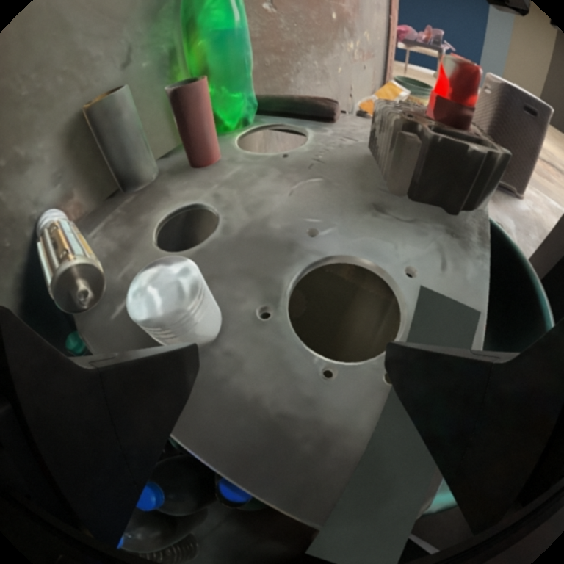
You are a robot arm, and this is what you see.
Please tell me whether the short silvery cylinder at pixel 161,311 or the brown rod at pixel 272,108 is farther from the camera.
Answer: The brown rod.
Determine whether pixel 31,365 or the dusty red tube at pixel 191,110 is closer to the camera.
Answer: Pixel 31,365.
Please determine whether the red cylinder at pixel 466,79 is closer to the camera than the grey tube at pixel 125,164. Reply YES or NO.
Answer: YES.
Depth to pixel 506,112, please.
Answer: 58.1 cm.
